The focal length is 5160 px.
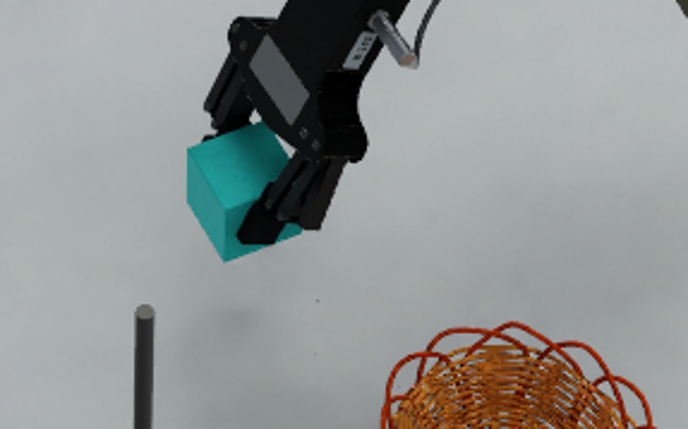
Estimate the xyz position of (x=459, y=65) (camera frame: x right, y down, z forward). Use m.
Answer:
(0.056, -0.072, 2.495)

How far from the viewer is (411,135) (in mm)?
2468

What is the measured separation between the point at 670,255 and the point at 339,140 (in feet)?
0.74

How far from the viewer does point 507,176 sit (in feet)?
8.05

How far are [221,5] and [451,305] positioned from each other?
21.0cm

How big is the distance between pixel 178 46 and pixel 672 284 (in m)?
0.27

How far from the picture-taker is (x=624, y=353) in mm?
2393

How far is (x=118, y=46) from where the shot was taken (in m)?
2.49

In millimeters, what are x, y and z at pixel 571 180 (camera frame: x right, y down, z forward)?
(108, -16, 2455)

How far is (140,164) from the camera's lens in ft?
8.04

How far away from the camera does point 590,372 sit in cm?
238.5

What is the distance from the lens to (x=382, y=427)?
225.9 centimetres

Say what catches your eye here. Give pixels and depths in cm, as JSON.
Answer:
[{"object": "teal block", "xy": [231, 166], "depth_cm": 232.4}]

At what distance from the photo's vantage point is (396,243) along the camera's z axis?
95.56 inches
